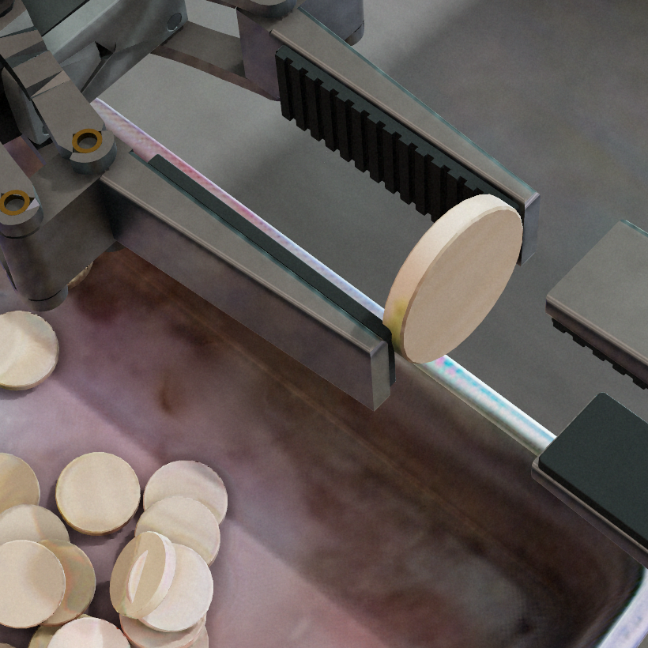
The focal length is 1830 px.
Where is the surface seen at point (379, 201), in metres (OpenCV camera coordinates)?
(0.043, -0.094, 1.409)

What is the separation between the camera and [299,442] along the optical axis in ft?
2.520

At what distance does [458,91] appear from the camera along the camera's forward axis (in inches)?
56.55

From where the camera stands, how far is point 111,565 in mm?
743

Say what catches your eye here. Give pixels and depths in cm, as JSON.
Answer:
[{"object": "wooden disc", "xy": [479, 262], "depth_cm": 34.2}]

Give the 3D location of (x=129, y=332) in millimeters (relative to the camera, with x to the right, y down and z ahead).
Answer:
(-84, 4, 783)

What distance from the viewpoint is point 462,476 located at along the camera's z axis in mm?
744

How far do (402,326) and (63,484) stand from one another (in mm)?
438

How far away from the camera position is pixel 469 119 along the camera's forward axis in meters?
1.427

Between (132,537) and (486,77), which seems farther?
(486,77)

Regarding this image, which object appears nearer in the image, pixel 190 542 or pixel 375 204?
pixel 190 542

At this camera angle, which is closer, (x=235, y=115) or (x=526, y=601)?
(x=526, y=601)

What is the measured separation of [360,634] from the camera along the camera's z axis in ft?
2.422

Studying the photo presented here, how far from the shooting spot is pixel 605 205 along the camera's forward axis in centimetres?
139.0

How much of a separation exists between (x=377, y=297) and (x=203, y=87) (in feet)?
0.759

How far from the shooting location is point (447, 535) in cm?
75.6

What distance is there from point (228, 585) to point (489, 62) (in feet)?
2.575

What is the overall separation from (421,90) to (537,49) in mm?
97
